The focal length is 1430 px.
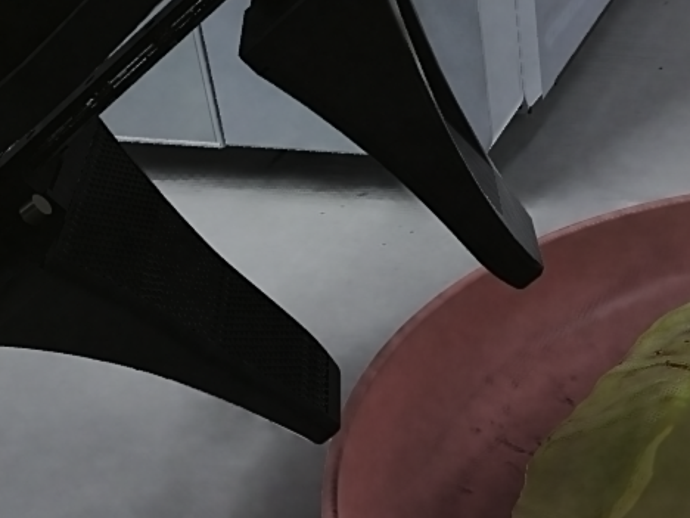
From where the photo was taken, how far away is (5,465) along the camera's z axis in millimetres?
372

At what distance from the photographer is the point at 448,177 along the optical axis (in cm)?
23.9

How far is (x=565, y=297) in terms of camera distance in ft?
1.20

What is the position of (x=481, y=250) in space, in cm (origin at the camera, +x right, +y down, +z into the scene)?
(2.4, -0.2, 24.9)

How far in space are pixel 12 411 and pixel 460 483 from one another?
13.5 cm

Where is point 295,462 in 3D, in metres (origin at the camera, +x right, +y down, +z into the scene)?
(-0.012, 0.050, 0.355)

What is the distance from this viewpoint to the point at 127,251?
25.3 cm

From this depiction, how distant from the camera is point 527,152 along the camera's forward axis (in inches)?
18.93

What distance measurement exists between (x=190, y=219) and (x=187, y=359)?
0.730 ft

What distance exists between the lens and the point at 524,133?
49.4cm

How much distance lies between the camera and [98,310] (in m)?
0.24

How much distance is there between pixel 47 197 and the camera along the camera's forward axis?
24.5 cm

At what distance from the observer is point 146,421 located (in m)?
0.38

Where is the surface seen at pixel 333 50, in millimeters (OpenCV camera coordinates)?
(-2, -32, 218)

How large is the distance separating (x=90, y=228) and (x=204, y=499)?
117mm
